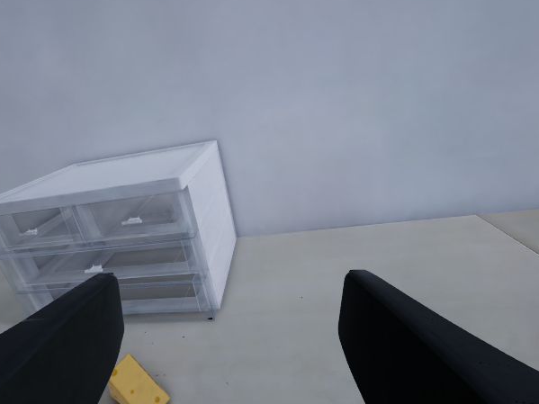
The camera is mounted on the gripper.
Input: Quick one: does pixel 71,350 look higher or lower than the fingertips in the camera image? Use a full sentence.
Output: In the camera image, pixel 71,350 appears lower than the fingertips.
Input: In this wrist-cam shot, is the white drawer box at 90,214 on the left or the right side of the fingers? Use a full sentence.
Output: The white drawer box at 90,214 is positioned to the gripper's left.
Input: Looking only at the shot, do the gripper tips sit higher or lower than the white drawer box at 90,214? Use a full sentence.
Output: In the shot, the gripper tips appear lower than the white drawer box at 90,214.
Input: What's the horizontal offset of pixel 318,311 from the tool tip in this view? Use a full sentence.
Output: Laterally, pixel 318,311 lies away from the gripper tips by 12.8 centimetres right.
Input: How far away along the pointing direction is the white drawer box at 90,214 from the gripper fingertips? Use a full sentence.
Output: Only counting the approach direction, the white drawer box at 90,214 is forward of the fingertip plane by 31.1 centimetres.
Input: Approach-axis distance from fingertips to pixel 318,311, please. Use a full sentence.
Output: Moving straight along its axis, the tool tip reaches the level of pixel 318,311 after 27.5 centimetres.
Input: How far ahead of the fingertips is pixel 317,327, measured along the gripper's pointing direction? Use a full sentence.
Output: The approach-axis offset between the TCP and pixel 317,327 is 24.9 centimetres.
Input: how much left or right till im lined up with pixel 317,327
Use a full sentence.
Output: The side-to-side move that centers the gripper on pixel 317,327 is 11.9 centimetres right.
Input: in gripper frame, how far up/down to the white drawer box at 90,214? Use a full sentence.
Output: In the gripper's frame, the vertical correction needed to align with the white drawer box at 90,214 is 9.9 centimetres down.
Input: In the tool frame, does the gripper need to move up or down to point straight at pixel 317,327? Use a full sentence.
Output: In the tool frame, pointing straight at pixel 317,327 requires the gripper to move down.
